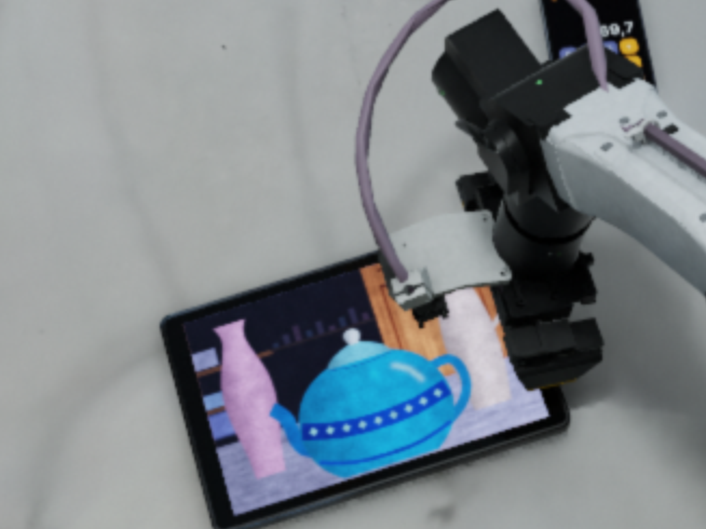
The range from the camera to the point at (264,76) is 1138 mm.
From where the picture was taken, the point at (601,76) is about 753 mm away.
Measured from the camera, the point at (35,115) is 1146 mm away.
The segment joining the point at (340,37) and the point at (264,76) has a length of 67 mm.
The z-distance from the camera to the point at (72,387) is 1048 mm.
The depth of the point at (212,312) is 1044 mm.
